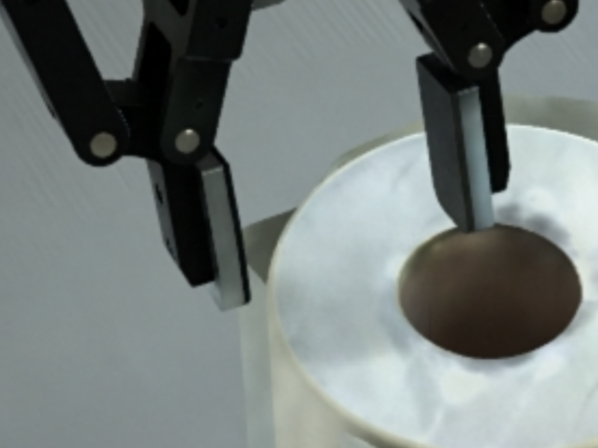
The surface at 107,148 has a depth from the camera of 0.65 m.
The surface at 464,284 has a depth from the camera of 0.74 m.
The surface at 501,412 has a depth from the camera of 0.69 m.
